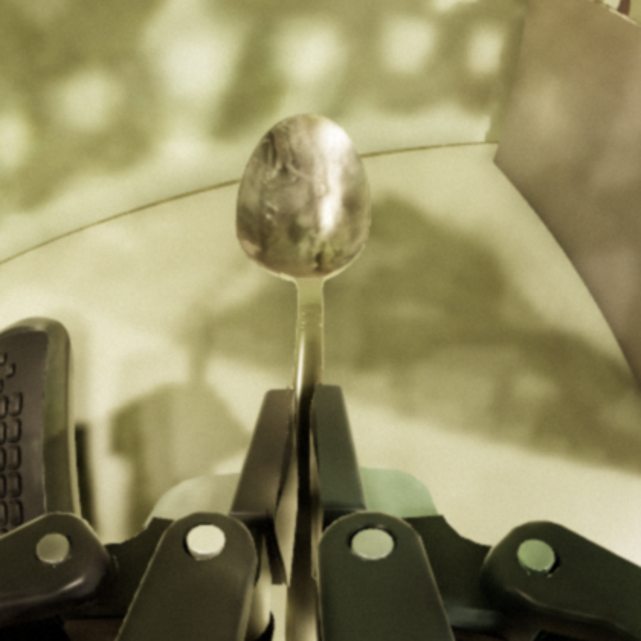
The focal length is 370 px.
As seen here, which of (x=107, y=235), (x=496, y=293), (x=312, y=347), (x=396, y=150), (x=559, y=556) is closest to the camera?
(x=559, y=556)

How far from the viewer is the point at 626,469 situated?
9.4 cm

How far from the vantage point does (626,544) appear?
8.0 cm

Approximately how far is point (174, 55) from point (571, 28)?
150mm

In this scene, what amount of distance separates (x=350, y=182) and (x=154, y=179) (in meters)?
0.097

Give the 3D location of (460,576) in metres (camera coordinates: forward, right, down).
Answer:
(0.033, 0.016, 0.029)

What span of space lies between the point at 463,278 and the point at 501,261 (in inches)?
0.87

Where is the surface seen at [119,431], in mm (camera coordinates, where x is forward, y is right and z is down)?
(108, -68, 37)

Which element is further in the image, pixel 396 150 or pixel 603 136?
pixel 396 150

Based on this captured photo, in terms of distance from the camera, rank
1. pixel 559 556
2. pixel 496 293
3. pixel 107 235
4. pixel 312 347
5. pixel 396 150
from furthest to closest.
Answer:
1. pixel 396 150
2. pixel 107 235
3. pixel 496 293
4. pixel 312 347
5. pixel 559 556

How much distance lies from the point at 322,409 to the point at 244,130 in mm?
133

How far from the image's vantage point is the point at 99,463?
0.333 ft

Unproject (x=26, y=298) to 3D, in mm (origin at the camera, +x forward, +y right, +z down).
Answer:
(137, -140, -12)

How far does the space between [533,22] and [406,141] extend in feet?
0.303

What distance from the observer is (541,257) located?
0.466ft

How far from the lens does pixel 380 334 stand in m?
0.124

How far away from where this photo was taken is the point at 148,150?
0.455 ft

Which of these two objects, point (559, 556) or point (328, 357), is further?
point (328, 357)

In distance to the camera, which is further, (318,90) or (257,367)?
(318,90)

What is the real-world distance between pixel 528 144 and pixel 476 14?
6.7 centimetres

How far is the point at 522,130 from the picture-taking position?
5.63 inches

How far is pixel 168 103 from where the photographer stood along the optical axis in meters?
0.124

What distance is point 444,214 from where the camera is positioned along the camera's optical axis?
0.154 m
